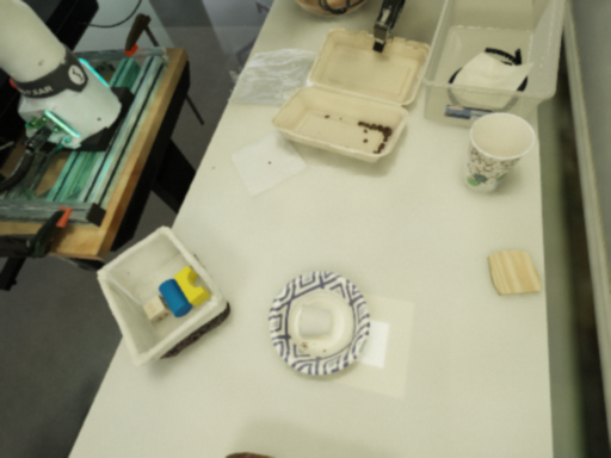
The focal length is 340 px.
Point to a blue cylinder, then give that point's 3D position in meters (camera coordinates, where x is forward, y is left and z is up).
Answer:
(176, 297), at (0.553, 0.213, -0.113)

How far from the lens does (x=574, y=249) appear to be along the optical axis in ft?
2.29

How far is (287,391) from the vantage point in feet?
1.64

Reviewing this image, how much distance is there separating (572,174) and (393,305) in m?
0.59

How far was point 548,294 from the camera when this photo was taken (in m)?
0.67

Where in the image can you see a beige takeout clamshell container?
(368, 97)

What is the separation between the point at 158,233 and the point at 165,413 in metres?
0.28

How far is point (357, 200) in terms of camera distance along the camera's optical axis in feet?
2.04

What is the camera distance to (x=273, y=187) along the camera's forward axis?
66.7 centimetres

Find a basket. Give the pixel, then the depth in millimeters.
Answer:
(143, 276), 596 millimeters

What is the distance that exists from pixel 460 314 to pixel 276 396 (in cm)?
30.1

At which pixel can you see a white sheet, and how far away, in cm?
(255,174), 68.7 cm

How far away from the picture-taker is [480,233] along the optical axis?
0.56 m

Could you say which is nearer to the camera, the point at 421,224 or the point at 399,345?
the point at 399,345

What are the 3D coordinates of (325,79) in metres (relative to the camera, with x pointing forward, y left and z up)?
(0.744, -0.044, 0.331)

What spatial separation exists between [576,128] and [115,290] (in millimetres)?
870

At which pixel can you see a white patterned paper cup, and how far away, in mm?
[511, 138], 537 mm

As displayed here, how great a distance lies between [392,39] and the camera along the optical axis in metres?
0.70

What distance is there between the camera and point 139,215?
2.556 ft

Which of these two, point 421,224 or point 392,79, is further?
point 392,79

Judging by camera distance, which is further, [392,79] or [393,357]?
[392,79]

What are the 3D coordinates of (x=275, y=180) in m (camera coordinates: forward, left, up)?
(0.673, 0.061, 0.097)
